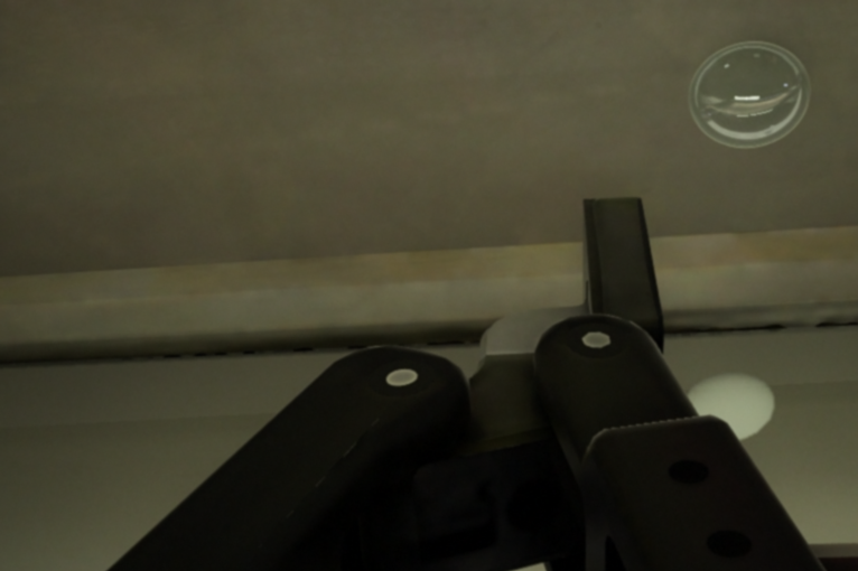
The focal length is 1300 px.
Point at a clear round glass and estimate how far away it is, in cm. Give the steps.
Location: (779, 92)
Edge pixels: (689, 94), (810, 94)
Size in pixels = 810 - 689 = 121 px
Actual size: about 1.9 cm
Depth = focal length * actual size / size in pixels = 1300 * 1.9 / 121 = 20.4 cm
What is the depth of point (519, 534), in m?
0.126
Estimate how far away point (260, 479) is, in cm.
10.6
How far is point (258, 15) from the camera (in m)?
0.191
